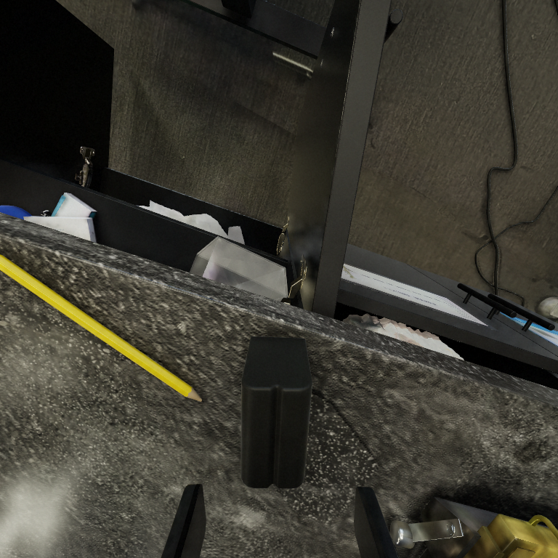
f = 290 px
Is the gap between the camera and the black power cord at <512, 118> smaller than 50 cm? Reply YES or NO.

NO

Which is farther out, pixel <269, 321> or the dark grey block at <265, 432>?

pixel <269, 321>

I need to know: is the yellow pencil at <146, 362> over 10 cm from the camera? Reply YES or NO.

YES

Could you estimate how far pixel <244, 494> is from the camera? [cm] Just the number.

25.2

